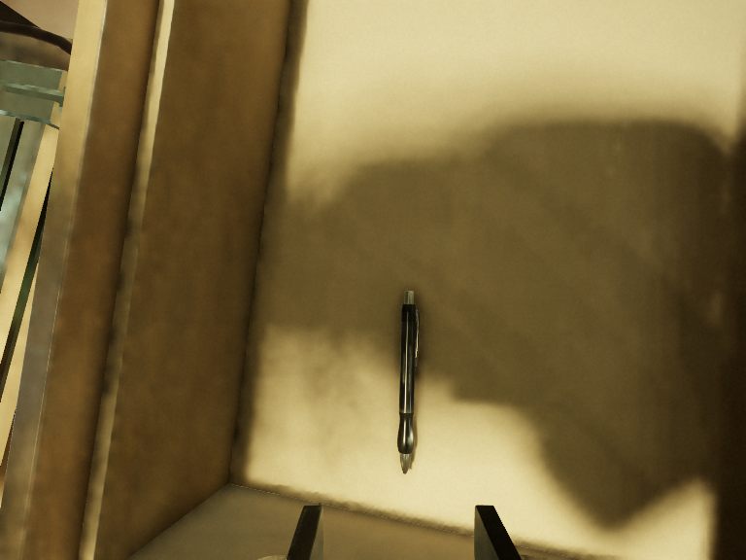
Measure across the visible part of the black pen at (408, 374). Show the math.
Physical size ≈ 14.3 cm
Opposite edges: (406, 474), (411, 290)
Size in the image = √((411 - 406)² + (474 - 290)²) = 184 px
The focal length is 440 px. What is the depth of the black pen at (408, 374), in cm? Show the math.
Depth = focal length · physical size / size in the image = 440 · 14.3 / 184 = 34.2 cm
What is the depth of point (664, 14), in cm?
34.4
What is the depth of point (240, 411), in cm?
38.7
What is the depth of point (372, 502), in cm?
36.0
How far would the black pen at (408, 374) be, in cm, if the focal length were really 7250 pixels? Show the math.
Depth = focal length · physical size / size in the image = 7250 · 14.3 / 184 = 563.5 cm
